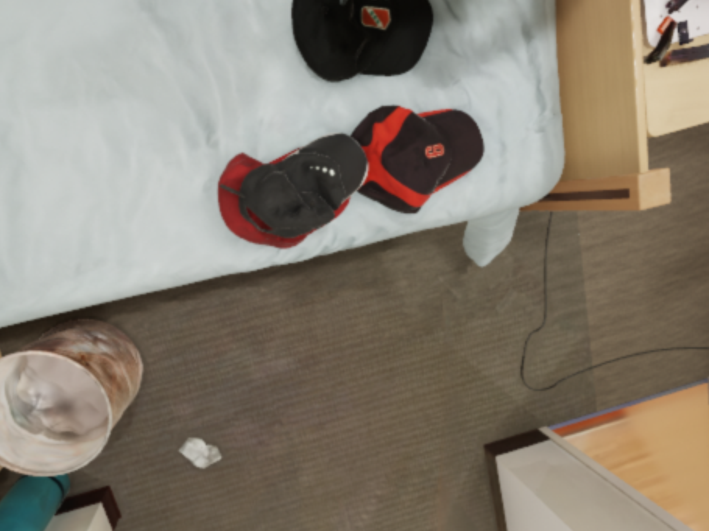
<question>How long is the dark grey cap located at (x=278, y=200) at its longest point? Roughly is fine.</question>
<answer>27 centimeters</answer>
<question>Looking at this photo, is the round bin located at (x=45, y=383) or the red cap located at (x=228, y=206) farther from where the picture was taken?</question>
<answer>The round bin</answer>
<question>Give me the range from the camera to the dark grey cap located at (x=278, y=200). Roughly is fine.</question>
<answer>82 centimeters</answer>
